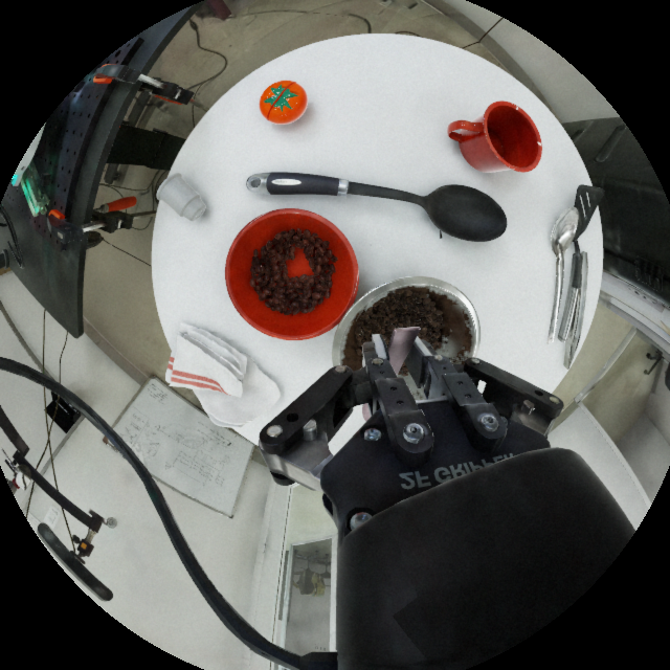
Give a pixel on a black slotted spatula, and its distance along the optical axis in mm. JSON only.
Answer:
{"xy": [572, 287], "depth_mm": 305}

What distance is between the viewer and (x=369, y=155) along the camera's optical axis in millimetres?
254

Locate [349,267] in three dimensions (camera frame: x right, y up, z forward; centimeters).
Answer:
(1.7, 8.0, 28.6)

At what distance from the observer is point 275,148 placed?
249 mm

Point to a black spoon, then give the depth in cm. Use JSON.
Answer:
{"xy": [454, 215], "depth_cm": 28.2}

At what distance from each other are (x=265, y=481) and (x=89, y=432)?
1224mm

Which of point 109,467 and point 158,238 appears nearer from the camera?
point 158,238

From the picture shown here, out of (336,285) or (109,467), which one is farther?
(109,467)

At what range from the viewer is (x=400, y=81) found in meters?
0.195

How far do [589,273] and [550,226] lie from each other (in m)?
0.174

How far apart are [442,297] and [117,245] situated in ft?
5.157

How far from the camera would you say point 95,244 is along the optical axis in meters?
0.307

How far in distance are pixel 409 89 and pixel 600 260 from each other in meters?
0.494

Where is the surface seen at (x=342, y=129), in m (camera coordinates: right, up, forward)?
(0.010, 0.259, 0.237)

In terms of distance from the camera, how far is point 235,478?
1.336 m

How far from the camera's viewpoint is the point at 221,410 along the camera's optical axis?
38.1cm

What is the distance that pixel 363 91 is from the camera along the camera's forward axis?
0.207 meters

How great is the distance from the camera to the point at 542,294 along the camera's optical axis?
332 mm

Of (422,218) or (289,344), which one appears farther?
(289,344)

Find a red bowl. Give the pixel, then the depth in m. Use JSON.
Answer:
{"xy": [296, 328], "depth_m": 0.326}

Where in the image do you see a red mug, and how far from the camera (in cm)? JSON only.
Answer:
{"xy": [507, 134], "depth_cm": 19.8}
